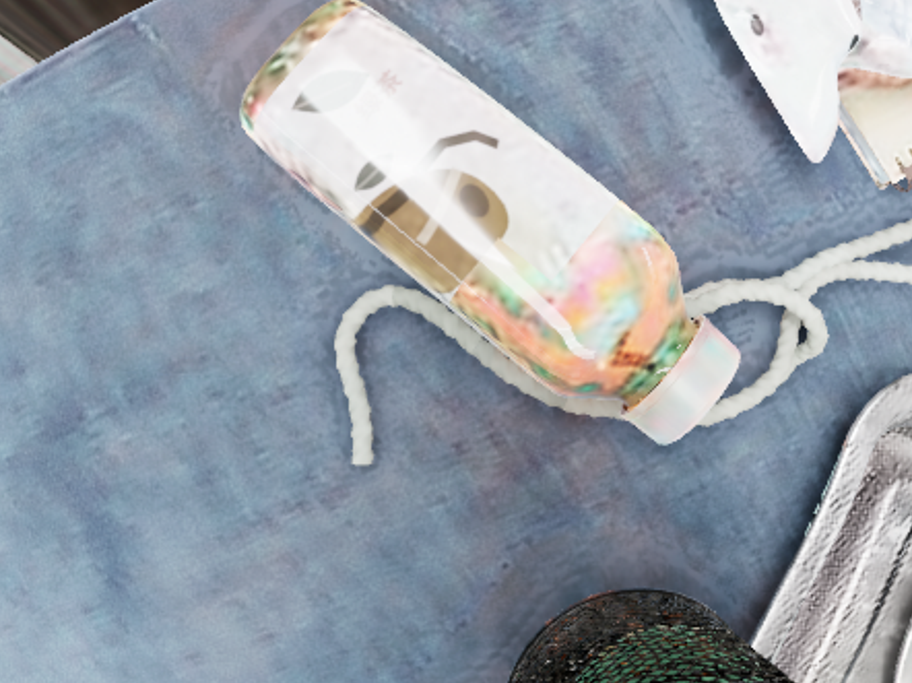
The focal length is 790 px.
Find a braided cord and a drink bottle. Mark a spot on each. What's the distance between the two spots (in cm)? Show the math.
Braided cord: at (745, 399), depth ~ 27.3 cm
Drink bottle: at (605, 335), depth ~ 22.4 cm
Offset in the image plane ~ 6.5 cm
Depth offset = 27.3 - 22.4 = 4.9 cm
Straight-line distance = sqrt(offset in the image plane**2 + depth offset**2) = sqrt(6.5**2 + 4.9**2) = 8.1 cm
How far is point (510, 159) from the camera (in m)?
0.228
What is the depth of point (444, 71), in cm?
23.5
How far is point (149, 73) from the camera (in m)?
0.292
